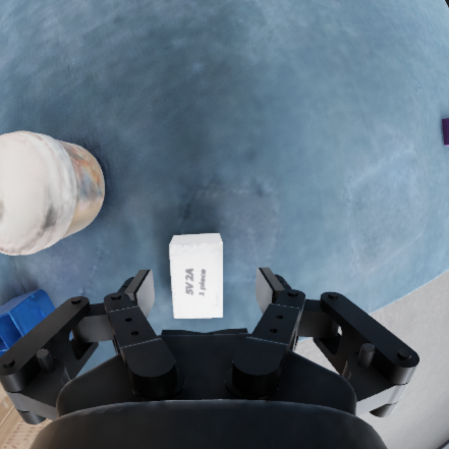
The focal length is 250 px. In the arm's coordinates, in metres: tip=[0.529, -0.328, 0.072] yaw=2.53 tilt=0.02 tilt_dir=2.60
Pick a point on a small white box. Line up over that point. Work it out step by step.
Small white box: pixel (188, 297)
Where the gripper would land: (203, 272)
Error right in the picture: about -0.011 m
Error up in the picture: about -0.019 m
Picture right, in the arm's axes = (cos(yaw), sin(yaw)) = (cos(2.53), sin(2.53)) = (-0.819, 0.574)
Picture up, in the arm's axes = (-sin(yaw), cos(yaw)) = (-0.574, -0.819)
Move = error right * picture right + error up * picture up = -0.011 * (-0.819, 0.574) + (-0.019) * (-0.574, -0.819) = (0.020, 0.009) m
Target = tip + move = (0.529, -0.328) + (0.020, 0.009) = (0.549, -0.319) m
Distance to move = sqrt(0.020^2 + 0.009^2) = 0.022 m
Lined up before moving (within 0.02 m)? 0.022 >= 0.02, so no
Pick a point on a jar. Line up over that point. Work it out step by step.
Jar: pixel (90, 184)
Where the gripper would land: (203, 272)
Error right in the picture: about -0.073 m
Error up in the picture: about 0.064 m
Picture right, in the arm's axes = (cos(yaw), sin(yaw)) = (cos(2.53), sin(2.53)) = (-0.819, 0.574)
Picture up, in the arm's axes = (-sin(yaw), cos(yaw)) = (-0.574, -0.819)
Move = error right * picture right + error up * picture up = -0.073 * (-0.819, 0.574) + 0.064 * (-0.574, -0.819) = (0.023, -0.094) m
Target = tip + move = (0.529, -0.328) + (0.023, -0.094) = (0.552, -0.422) m
Distance to move = sqrt(0.023^2 + (-0.094)^2) = 0.097 m
Lined up before moving (within 0.02 m)? 0.097 >= 0.02, so no
